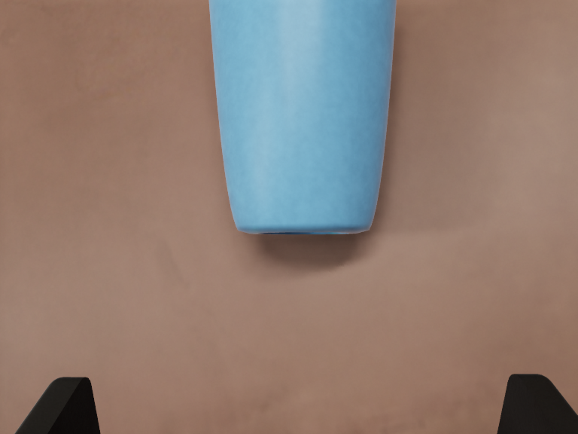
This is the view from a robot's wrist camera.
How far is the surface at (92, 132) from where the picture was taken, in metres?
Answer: 0.249 metres
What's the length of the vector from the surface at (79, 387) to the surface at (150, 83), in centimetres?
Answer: 19.5 centimetres
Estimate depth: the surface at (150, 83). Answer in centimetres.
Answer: 24.7 centimetres
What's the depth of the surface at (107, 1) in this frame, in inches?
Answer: 10.3 inches
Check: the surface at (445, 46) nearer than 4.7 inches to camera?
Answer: nope
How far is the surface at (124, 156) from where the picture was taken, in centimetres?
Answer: 24.3 centimetres
